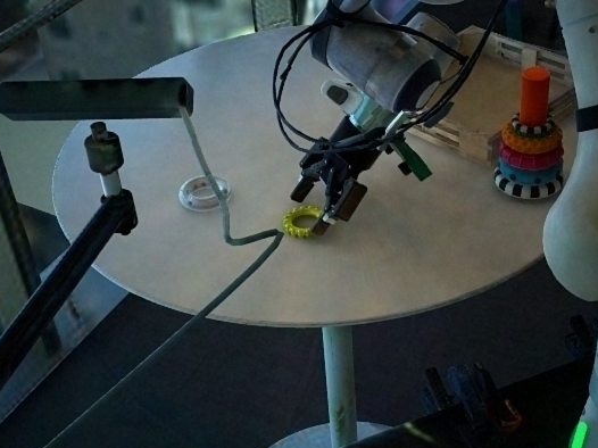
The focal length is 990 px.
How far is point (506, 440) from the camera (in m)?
1.19
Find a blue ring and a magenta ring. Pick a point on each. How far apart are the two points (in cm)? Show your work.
Blue ring: at (518, 176), depth ≈ 148.4 cm
Magenta ring: at (517, 162), depth ≈ 146.9 cm
Gap across the image ≈ 2.2 cm
Depth gap = 148.4 - 146.9 = 1.5 cm
Straight-line distance = √(gap across the image² + depth gap²) = √(2.2² + 1.5²) = 2.7 cm
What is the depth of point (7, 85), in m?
0.89
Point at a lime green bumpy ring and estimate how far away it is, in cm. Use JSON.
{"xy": [295, 214], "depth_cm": 150.2}
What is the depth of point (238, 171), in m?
1.63
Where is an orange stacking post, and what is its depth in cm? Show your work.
Location: (529, 112)
Opposite edges: (532, 127), (536, 67)
Size in the image = √((536 - 532)² + (127 - 67)²) = 60 px
Actual size ≈ 8.7 cm
Depth = focal length × actual size / size in the image = 990 × 8.7 / 60 = 143.6 cm
